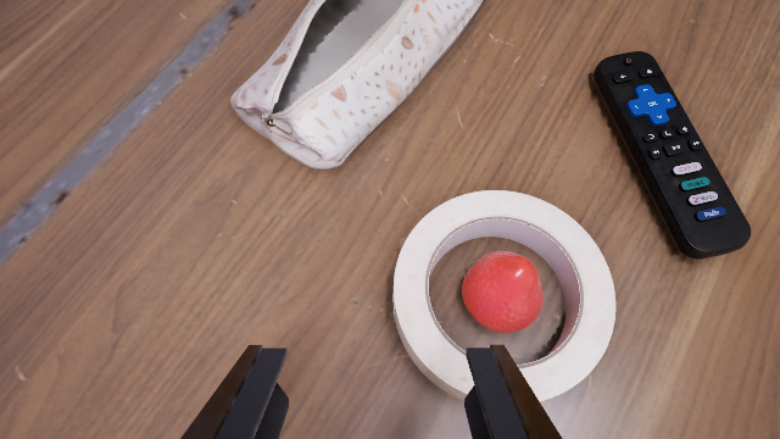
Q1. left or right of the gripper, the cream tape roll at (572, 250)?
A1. right

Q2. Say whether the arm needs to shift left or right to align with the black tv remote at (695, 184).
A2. right

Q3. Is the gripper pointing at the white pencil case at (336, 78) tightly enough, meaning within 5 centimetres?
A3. no

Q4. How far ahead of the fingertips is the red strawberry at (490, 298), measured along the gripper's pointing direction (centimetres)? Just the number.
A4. 9.3

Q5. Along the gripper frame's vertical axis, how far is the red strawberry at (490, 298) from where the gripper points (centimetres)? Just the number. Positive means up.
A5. -1.0

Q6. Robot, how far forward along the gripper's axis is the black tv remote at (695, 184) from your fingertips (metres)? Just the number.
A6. 0.145

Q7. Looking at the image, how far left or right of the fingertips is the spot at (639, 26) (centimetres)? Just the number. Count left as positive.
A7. -18.1

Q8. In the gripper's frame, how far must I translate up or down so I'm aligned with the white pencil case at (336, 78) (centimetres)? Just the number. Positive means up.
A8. 9.7

